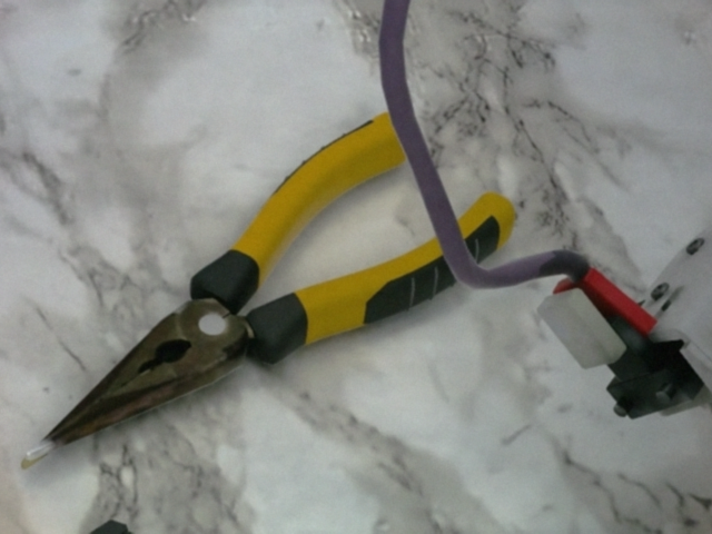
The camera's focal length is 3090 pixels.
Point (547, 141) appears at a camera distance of 947 mm.
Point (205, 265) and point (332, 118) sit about 73 mm from each other.
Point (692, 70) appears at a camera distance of 974 mm.
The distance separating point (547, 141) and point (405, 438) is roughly 128 mm.
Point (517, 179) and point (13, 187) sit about 152 mm from each other.
